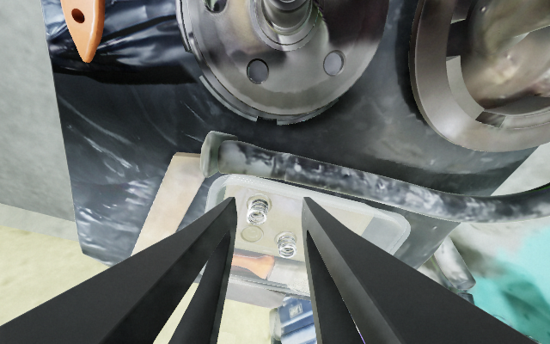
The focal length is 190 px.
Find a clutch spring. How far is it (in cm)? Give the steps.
Position in the image: (265, 210)
Endpoints: (255, 225), (259, 198)
Size in the image = √((259 - 255)² + (225 - 198)²) = 27 px
Physical size ≈ 2.5 cm
Distance from the camera = focal length × physical size / size in the image = 190 × 2.5 / 27 = 17.6 cm
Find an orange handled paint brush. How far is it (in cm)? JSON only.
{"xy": [77, 27], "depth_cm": 12.0}
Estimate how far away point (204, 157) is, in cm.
12.0
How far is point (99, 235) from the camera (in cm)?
21.0
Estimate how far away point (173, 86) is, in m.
0.145
